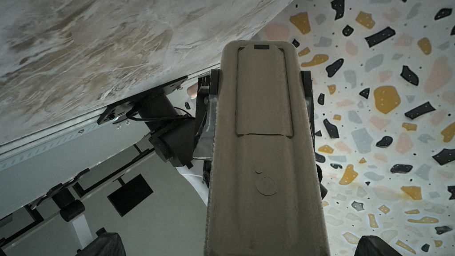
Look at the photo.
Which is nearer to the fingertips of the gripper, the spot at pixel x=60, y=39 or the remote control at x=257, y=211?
The remote control at x=257, y=211.
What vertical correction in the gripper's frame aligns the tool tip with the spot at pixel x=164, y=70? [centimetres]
4.8 cm down.
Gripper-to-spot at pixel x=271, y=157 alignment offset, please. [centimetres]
1.3 cm right and 2.0 cm up.
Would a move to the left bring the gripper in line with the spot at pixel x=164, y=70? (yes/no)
Yes.
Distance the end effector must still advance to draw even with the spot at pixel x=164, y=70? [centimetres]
Around 35.0 cm.
